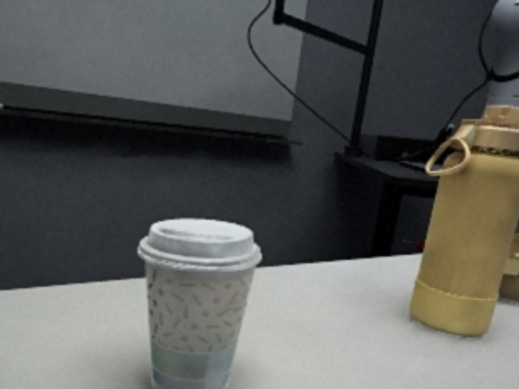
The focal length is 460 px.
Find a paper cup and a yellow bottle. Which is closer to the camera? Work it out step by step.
Paper cup: at (185, 306), depth ≈ 31.9 cm
Yellow bottle: at (476, 269), depth ≈ 51.3 cm
Comparison: 31.9 < 51.3
Answer: paper cup
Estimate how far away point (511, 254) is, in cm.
71.7
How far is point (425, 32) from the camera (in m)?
2.114
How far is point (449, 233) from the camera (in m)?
0.520
